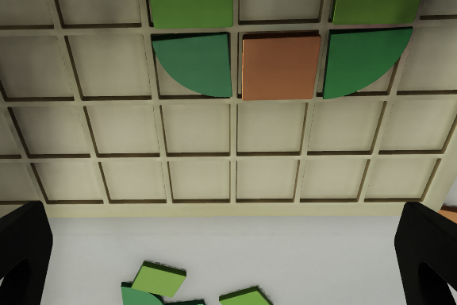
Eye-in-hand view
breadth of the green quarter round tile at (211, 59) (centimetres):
2.4
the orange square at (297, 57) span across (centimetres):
2.6
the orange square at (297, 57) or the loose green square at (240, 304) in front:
orange square
